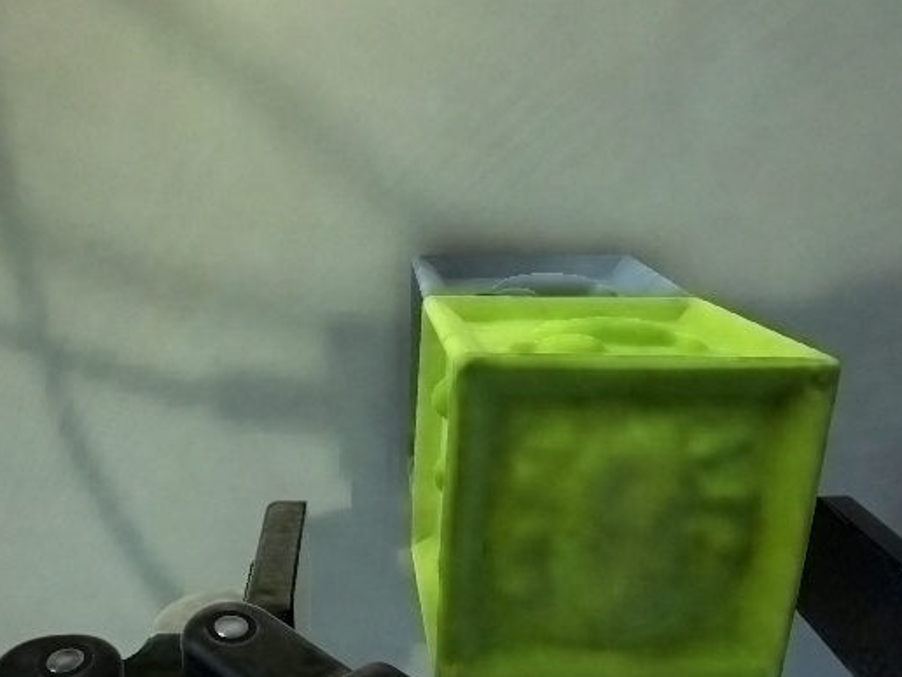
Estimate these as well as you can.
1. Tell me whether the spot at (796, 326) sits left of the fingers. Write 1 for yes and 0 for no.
0
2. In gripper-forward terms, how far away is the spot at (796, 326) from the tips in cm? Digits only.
7.2
